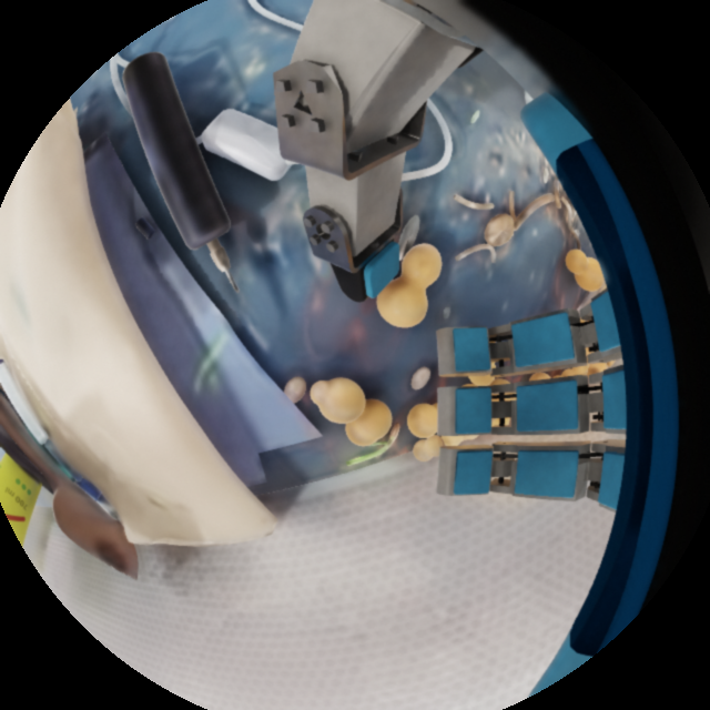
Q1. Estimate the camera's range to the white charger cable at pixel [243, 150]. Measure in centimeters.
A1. 8.1 centimeters

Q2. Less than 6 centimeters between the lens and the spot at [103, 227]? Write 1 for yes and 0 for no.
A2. 0

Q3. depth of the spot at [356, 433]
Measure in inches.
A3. 6.8 inches

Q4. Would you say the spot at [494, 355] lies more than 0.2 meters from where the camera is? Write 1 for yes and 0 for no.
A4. 0

